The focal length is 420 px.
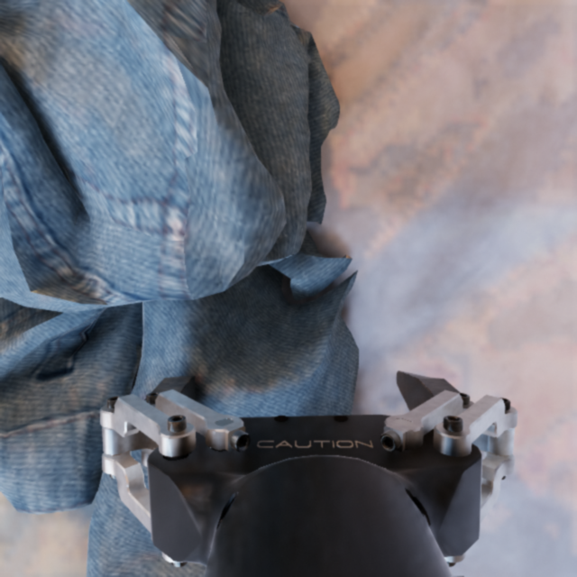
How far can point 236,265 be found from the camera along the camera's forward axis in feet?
0.484

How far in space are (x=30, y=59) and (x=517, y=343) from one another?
278 millimetres

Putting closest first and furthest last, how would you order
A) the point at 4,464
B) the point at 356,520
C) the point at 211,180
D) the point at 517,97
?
the point at 356,520 < the point at 211,180 < the point at 4,464 < the point at 517,97

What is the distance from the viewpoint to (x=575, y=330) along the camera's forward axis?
0.256 m

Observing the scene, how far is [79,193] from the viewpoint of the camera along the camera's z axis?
0.167 meters

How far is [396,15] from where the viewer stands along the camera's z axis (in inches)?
10.54

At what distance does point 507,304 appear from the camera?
0.855ft

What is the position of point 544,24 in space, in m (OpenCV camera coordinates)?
(0.163, -0.168, 0.266)

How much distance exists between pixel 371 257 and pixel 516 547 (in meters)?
0.195

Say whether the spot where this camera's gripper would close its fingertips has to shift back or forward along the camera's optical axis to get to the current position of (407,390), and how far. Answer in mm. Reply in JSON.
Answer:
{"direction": "back", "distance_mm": 33}

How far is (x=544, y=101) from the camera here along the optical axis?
26.1cm

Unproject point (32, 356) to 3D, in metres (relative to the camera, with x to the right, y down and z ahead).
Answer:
(-0.125, 0.033, 0.204)

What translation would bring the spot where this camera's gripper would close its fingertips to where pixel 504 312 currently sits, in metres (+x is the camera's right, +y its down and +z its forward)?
(0.127, -0.030, 0.027)

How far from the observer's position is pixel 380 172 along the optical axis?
230 mm

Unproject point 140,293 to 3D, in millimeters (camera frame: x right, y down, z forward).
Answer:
(-55, 2, 155)

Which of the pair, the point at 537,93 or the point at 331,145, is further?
the point at 537,93

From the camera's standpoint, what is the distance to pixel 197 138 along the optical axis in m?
0.130

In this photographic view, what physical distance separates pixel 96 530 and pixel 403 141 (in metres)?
0.255

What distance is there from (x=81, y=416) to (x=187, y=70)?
0.166m

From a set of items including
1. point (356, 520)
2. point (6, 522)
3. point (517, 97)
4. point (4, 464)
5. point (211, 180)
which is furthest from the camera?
point (517, 97)

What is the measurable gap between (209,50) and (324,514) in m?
0.132

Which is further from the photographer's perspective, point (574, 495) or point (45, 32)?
point (574, 495)

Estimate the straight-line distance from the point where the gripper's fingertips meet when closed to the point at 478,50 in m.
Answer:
0.219

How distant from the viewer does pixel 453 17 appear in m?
0.257

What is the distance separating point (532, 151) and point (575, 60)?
0.070 meters

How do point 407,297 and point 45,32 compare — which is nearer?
point 45,32

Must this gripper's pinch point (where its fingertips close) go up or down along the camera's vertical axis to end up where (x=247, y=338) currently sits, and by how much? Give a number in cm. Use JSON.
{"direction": "up", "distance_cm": 2.0}
